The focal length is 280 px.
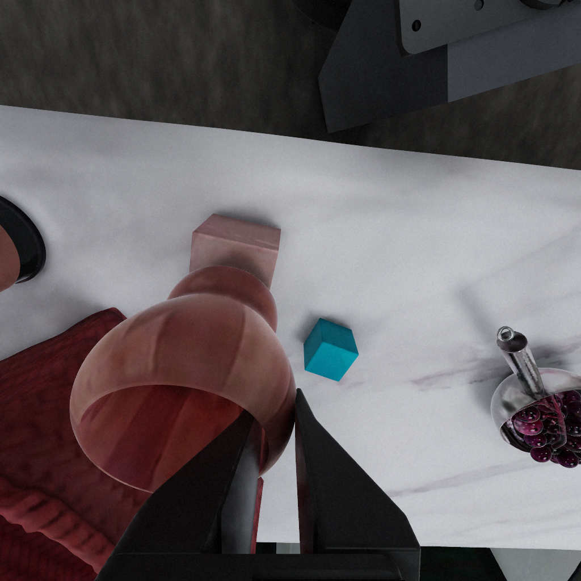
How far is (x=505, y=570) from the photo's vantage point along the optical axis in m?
1.068

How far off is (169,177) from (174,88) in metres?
0.768

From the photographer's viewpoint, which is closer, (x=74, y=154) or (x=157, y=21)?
(x=74, y=154)

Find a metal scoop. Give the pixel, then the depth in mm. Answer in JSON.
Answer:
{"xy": [525, 376], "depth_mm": 248}

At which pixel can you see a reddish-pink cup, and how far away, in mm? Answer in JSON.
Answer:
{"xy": [135, 414], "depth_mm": 141}

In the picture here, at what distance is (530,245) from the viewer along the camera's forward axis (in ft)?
0.849

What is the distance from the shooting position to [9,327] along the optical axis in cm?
29.7

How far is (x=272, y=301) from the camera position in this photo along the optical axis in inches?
7.19

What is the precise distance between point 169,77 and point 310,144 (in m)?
0.792

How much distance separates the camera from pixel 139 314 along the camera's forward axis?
0.116m

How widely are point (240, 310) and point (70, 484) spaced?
17.6 cm

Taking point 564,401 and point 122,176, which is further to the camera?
point 564,401

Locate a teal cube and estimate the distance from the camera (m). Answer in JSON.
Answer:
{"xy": [340, 352], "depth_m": 0.262}

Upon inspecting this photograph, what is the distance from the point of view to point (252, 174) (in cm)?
23.5

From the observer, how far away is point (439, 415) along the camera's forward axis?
36.5cm

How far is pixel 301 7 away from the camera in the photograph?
0.648 m

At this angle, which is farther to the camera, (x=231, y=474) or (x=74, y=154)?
(x=74, y=154)

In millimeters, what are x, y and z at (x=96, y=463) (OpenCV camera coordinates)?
(-81, 72, 117)

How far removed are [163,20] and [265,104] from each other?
0.315 m

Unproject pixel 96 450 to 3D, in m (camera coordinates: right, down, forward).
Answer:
(-0.081, 0.067, 0.117)
